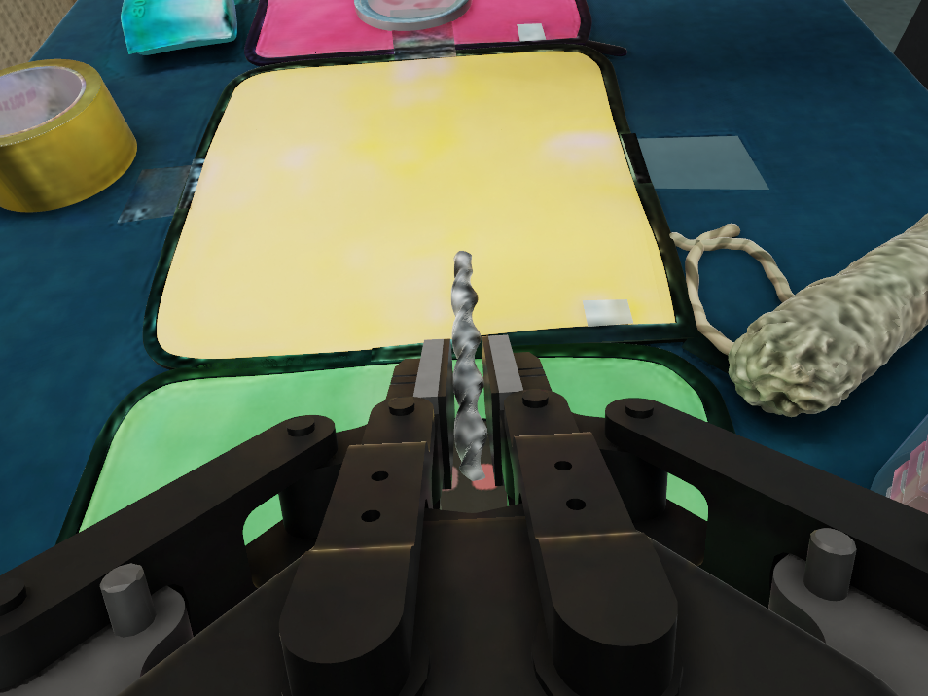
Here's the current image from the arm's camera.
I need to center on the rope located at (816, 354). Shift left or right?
right

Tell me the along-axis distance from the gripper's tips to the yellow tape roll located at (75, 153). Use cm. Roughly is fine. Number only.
26

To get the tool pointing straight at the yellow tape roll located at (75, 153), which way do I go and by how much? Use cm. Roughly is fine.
24 to the left, 4 up

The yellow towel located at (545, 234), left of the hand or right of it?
right

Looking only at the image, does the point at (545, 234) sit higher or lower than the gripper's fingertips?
Higher

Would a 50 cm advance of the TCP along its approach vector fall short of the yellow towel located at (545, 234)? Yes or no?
No

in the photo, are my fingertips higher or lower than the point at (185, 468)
Higher

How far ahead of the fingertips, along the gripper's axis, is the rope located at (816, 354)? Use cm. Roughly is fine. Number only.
9

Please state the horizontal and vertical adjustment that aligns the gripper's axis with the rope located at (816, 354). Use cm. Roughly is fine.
15 to the right, 3 down

